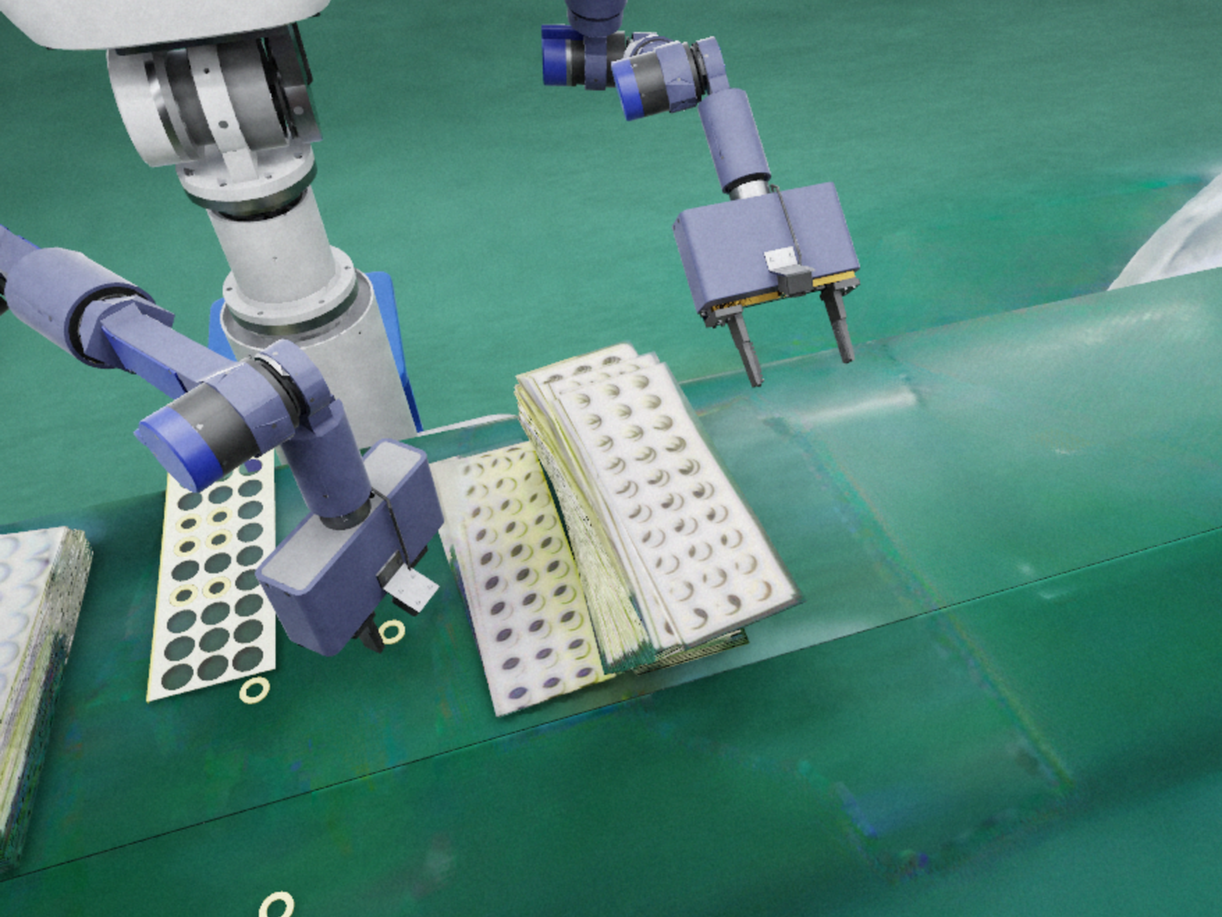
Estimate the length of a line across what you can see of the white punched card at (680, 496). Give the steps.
Physical size ≈ 10.5 cm
Opposite edges: (623, 526), (730, 472)
Size in the image = √((730 − 623)² + (526 − 472)²) = 120 px
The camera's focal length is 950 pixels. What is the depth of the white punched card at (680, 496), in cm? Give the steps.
Depth = focal length × physical size / size in the image = 950 × 10.5 / 120 = 83.1 cm
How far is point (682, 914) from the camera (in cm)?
68.8
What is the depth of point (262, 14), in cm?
77.0
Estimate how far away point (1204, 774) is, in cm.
77.0
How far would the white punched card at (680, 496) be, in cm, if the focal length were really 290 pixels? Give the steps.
Depth = focal length × physical size / size in the image = 290 × 10.5 / 120 = 25.4 cm
